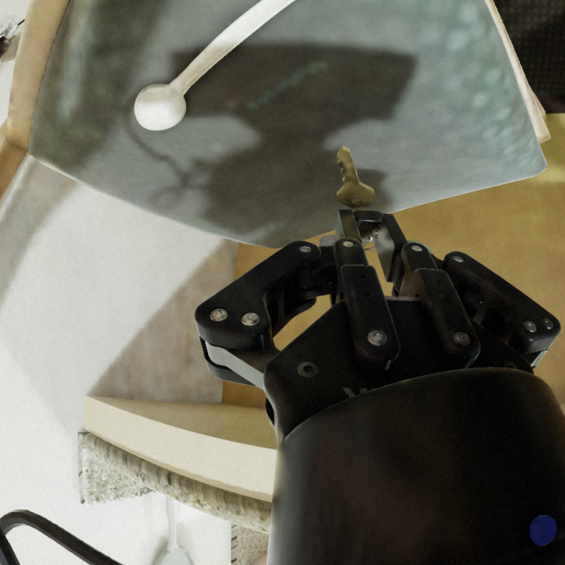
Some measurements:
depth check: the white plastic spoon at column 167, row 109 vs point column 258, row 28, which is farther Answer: the white plastic spoon at column 167, row 109
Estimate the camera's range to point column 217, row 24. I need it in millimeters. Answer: 124 millimeters
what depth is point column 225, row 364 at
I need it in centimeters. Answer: 9.7 centimeters
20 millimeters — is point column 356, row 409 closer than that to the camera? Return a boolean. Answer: false
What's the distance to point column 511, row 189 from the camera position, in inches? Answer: 23.4 inches
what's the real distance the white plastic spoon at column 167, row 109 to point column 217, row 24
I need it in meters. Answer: 0.068 meters
